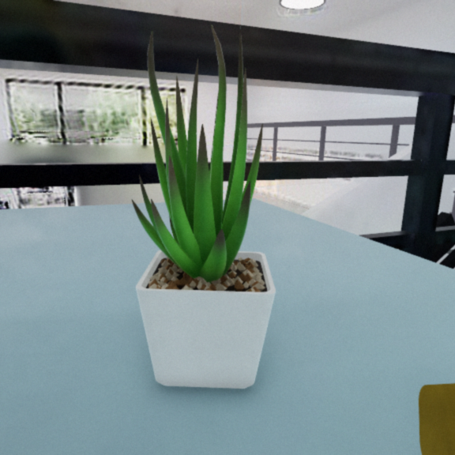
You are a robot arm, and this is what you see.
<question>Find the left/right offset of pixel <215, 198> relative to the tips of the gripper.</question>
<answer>right by 0.3 inches</answer>
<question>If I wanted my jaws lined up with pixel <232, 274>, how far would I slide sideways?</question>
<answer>right by 0.6 inches</answer>
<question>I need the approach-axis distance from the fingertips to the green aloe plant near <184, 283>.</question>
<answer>approx. 2.9 inches</answer>
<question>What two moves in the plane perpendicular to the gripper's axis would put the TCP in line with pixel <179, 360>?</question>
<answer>left by 0.2 inches, down by 0.5 inches</answer>
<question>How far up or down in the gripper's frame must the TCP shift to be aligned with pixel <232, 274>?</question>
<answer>up by 0.7 inches</answer>
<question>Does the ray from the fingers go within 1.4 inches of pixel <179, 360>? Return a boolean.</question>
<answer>true</answer>
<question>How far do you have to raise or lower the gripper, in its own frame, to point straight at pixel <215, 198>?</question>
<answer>up by 1.9 inches</answer>
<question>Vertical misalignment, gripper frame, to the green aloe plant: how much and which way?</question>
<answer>up by 0.6 inches</answer>
